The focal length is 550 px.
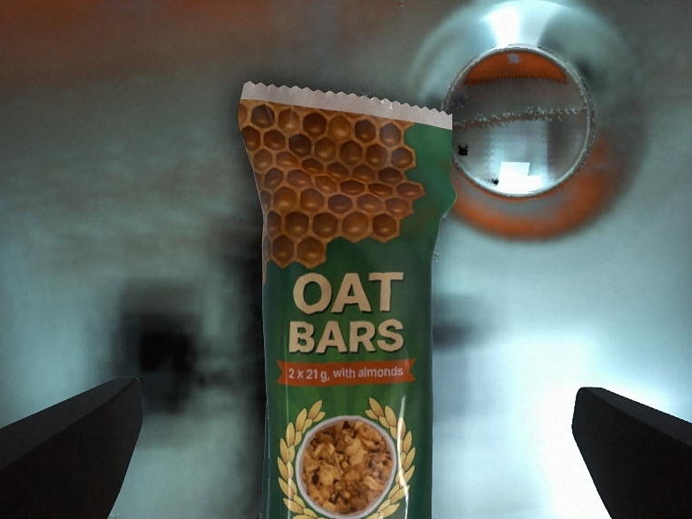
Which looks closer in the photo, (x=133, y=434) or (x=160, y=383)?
(x=133, y=434)

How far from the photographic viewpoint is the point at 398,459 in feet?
0.408

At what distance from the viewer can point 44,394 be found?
13.8cm

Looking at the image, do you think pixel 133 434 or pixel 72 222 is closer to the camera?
pixel 133 434

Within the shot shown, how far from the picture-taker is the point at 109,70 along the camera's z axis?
0.140 meters

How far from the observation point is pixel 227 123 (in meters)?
0.144

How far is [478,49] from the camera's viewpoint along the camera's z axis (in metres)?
0.160

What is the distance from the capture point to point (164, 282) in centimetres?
14.2

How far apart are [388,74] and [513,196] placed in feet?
0.165

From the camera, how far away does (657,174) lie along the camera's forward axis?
0.159 metres

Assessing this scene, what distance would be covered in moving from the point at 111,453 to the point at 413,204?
0.082 meters

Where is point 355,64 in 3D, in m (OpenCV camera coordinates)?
(0.002, -0.053, 0.149)

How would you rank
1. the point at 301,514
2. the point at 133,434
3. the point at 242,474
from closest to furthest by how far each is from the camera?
the point at 133,434 < the point at 301,514 < the point at 242,474

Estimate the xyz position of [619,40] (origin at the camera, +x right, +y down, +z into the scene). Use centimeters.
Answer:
(7.7, -6.2, 15.9)

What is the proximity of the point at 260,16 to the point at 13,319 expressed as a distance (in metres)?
0.102

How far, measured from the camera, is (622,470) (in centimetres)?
9.4

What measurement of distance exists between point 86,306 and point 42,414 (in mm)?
61
